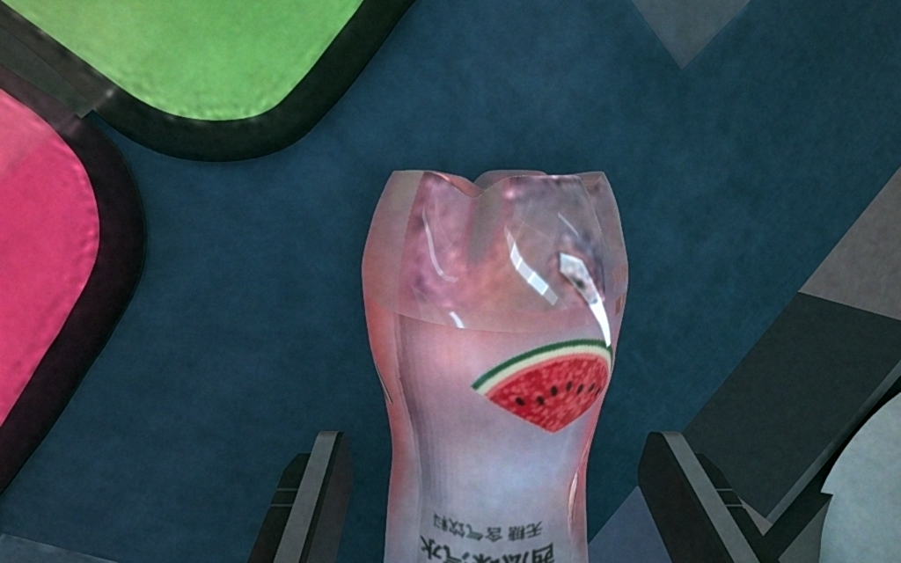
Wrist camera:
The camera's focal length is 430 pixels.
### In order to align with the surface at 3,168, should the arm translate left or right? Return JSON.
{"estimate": "left"}

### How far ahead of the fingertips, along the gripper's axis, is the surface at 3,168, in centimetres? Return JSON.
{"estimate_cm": 1.6}

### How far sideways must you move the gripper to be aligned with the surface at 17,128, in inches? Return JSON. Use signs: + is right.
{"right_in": -4.6}

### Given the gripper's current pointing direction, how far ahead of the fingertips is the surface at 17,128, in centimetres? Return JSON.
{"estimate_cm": 1.9}

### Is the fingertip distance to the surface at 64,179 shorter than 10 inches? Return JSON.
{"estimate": true}

